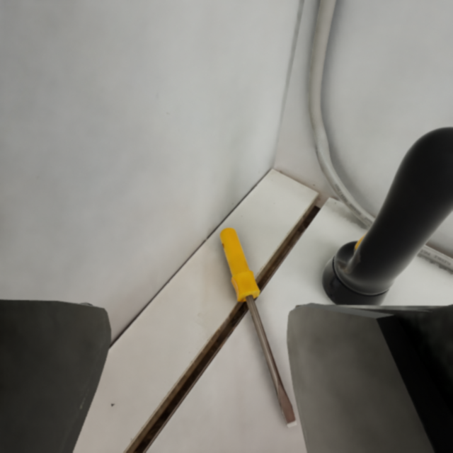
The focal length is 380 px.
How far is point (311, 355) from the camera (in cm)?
7.0
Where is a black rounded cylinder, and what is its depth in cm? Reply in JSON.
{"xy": [429, 201], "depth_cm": 16.7}
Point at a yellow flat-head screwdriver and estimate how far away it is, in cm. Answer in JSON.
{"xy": [239, 282], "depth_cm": 25.9}
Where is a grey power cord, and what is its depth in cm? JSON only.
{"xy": [316, 102], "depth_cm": 26.4}
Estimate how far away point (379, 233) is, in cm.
19.9
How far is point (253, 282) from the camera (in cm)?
26.0
